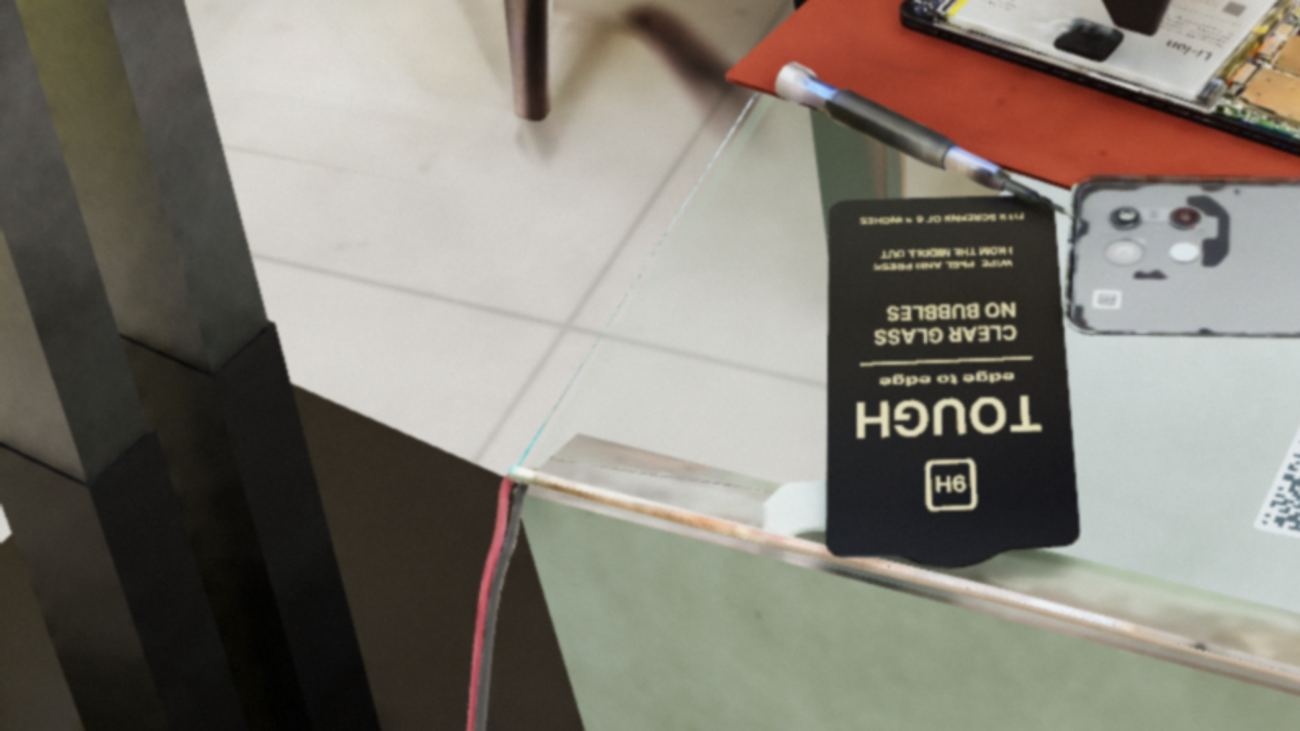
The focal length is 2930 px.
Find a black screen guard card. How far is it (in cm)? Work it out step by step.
Pixel: (967, 373)
Opposite edges: (827, 386), (1067, 379)
Span in the image = √((1067 − 827)² + (386 − 379)²) = 240 px
Real span ≈ 7.1 cm
Depth = focal length × real span / span in the image = 2930 × 7.1 / 240 = 86.7 cm
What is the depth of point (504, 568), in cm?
80.5
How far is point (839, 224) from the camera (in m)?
0.916
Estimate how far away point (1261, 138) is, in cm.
92.9
